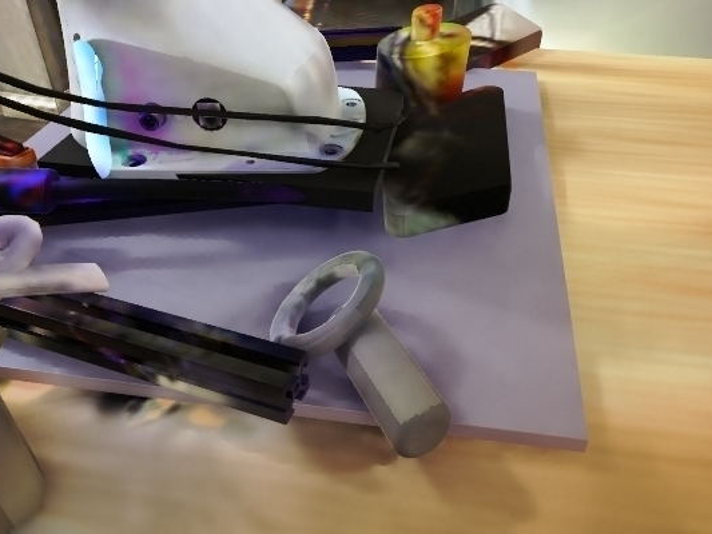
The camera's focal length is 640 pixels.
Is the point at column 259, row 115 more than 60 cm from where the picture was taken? No.
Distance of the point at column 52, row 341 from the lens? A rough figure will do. 34 cm.
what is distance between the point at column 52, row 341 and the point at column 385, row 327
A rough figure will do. 18 cm.
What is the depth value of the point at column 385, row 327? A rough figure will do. 32 cm.
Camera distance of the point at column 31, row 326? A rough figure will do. 35 cm.
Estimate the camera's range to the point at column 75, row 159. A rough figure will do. 44 cm.
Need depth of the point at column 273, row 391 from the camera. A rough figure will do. 29 cm.
